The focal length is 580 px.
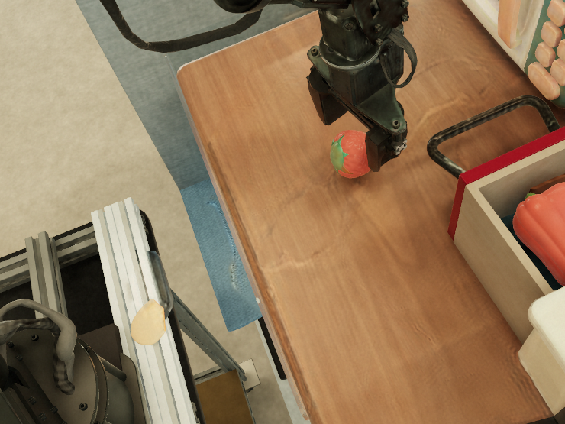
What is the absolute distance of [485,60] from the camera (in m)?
0.53

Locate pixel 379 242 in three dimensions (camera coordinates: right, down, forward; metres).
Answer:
(0.077, 0.024, 0.464)

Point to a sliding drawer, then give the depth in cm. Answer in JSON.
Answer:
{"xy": [497, 260], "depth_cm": 38.5}

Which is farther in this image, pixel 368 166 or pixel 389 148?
pixel 368 166

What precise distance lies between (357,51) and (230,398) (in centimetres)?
69.5

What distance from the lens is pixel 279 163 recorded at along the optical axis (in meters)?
0.52

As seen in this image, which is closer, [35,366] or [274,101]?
[35,366]

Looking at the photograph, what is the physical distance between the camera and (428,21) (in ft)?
1.86

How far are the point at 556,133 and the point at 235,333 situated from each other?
0.85 m

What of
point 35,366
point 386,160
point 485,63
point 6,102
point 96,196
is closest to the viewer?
point 35,366

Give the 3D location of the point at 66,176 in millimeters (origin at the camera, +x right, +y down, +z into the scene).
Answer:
(-519, -86, 1400)

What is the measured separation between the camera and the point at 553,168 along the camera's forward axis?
401mm

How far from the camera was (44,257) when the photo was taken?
502 millimetres

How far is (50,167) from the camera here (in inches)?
55.89

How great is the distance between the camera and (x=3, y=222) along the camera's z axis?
1.36 meters

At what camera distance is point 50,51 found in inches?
63.81

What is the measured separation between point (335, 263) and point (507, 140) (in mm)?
179

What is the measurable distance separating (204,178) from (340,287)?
0.35 meters
